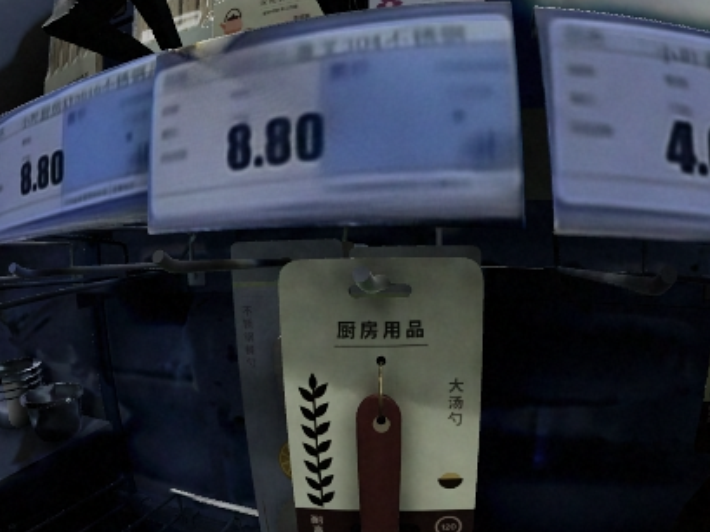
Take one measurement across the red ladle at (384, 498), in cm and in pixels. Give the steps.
Real size ≈ 7.0 cm
Edge pixels: (295, 498), (475, 498)
Size in pixels = 475 − 295 = 180 px
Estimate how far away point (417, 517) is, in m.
0.18
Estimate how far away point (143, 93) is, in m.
0.10
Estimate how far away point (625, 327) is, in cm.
42.5
